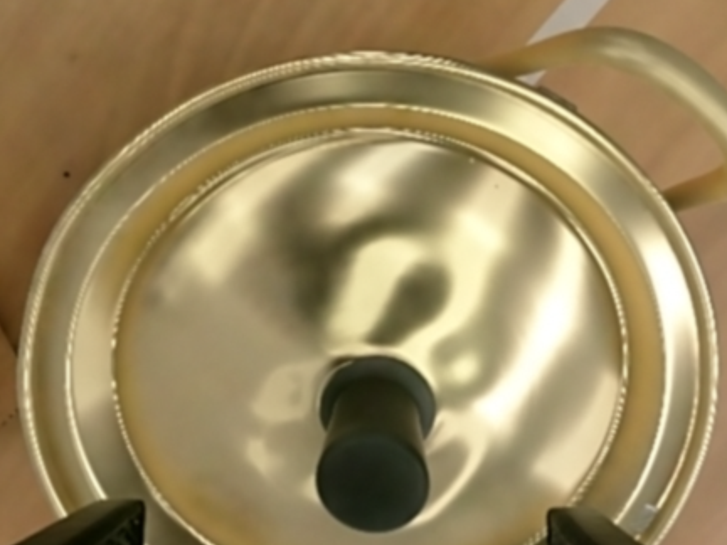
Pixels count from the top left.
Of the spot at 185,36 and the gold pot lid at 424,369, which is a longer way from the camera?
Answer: the spot at 185,36
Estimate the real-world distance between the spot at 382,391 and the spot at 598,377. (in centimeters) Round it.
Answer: ~6 cm
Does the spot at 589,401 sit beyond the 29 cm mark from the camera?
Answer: nope
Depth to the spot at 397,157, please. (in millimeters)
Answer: ~124 mm
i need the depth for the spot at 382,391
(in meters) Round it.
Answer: ~0.13 m
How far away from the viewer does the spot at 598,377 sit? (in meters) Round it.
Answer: ~0.15 m
